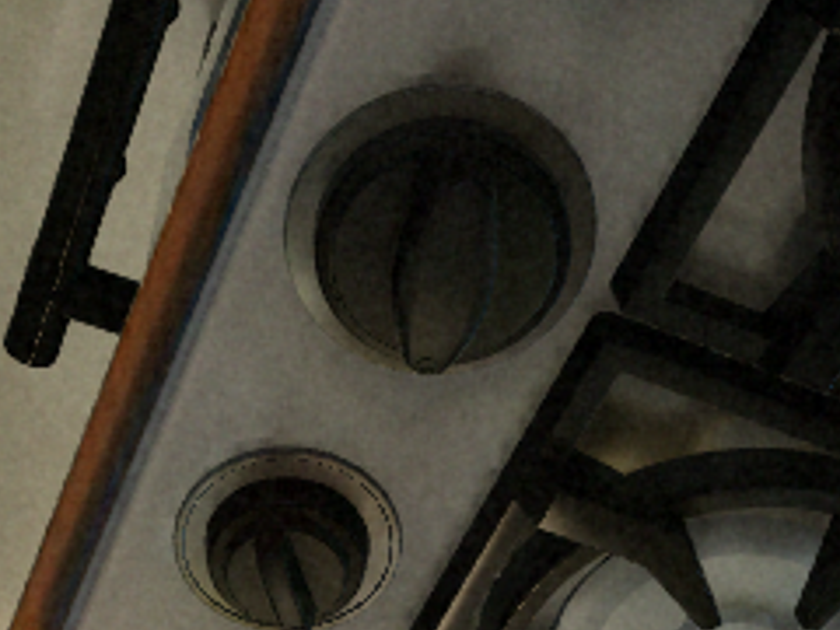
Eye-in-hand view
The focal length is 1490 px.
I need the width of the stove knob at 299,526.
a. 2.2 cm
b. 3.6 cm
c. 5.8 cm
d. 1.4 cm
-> b
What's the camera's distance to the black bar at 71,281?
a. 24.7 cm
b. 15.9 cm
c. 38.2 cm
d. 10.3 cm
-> c
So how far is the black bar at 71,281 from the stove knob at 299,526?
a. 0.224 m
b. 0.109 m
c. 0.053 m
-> b
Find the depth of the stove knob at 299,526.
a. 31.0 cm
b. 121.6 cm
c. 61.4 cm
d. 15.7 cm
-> a
